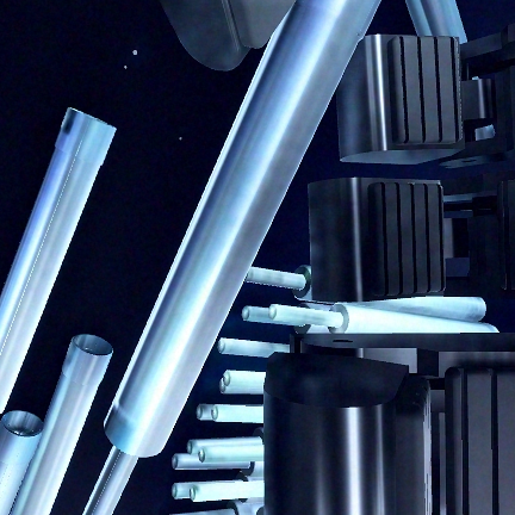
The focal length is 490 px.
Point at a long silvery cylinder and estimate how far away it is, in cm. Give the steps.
Position in the image: (187, 290)
Endpoints: (185, 234), (250, 266)
Size in the image = √((250 - 185)² + (266 - 234)²) = 72 px
Actual size ≈ 1.5 cm
Depth = focal length · actual size / size in the image = 490 · 1.5 / 72 = 10.2 cm
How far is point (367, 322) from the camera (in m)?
0.213
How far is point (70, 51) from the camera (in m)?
0.159
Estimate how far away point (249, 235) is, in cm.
9.9
